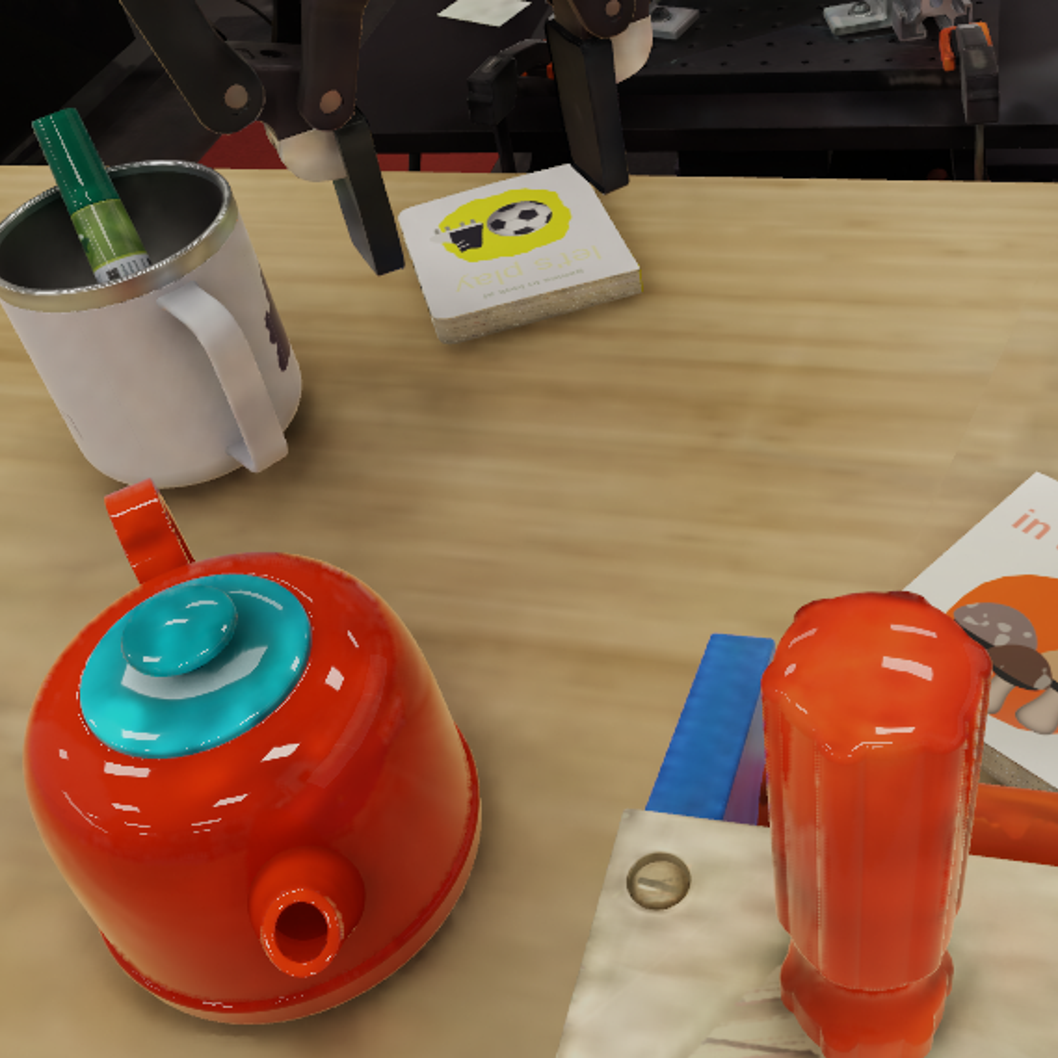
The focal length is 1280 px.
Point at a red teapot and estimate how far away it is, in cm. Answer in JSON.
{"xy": [263, 902], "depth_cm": 25.9}
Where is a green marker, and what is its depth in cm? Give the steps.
Pixel: (118, 246)
Opposite edges: (83, 250), (135, 229)
Size in the image = sqrt((135 - 83)^2 + (250 - 229)^2) = 56 px
Real size: about 2.0 cm
Depth = focal length * real size / size in the image = 1280 * 2.0 / 56 = 45.7 cm
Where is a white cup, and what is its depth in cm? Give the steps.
Pixel: (186, 357)
Opposite edges: (39, 374), (267, 286)
Size in the image = sqrt((267 - 39)^2 + (374 - 286)^2) = 244 px
Real size: about 8.6 cm
Depth = focal length * real size / size in the image = 1280 * 8.6 / 244 = 45.1 cm
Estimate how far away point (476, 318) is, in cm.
53.3
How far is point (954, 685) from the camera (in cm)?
13.4
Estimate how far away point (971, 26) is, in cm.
73.0
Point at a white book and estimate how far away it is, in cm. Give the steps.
Pixel: (480, 285)
Opposite edges: (418, 279), (613, 225)
Size in the image = sqrt((613 - 418)^2 + (279 - 225)^2) = 202 px
Real size: about 9.0 cm
Depth = focal length * real size / size in the image = 1280 * 9.0 / 202 = 57.0 cm
